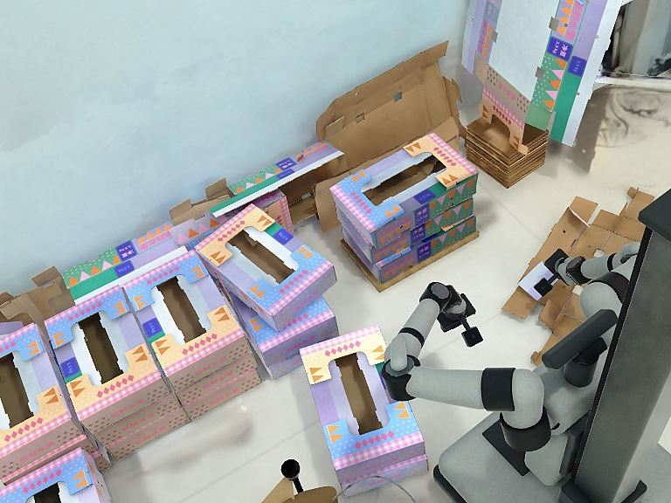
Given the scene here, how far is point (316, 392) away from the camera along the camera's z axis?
2095 mm

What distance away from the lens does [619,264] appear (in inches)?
74.16

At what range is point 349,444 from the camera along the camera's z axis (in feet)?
6.49

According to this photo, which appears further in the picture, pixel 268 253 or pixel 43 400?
pixel 268 253

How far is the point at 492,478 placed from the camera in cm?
186.2

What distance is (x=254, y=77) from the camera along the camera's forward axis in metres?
2.41

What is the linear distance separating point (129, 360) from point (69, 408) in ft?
0.68

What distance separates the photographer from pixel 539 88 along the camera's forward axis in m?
2.39

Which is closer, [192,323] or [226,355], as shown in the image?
[226,355]

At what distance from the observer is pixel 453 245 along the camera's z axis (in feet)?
8.41

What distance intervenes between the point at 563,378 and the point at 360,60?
1.47 meters

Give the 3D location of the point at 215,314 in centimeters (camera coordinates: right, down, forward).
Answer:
(-35.6, 18.8, 218.8)

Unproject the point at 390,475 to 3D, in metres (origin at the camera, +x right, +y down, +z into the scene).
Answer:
(0.151, 0.622, 2.047)

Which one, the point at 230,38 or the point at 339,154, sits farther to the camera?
the point at 339,154

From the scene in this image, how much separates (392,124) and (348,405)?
119.8 centimetres

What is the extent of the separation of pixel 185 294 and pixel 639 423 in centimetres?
146.8

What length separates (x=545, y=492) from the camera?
182.1cm
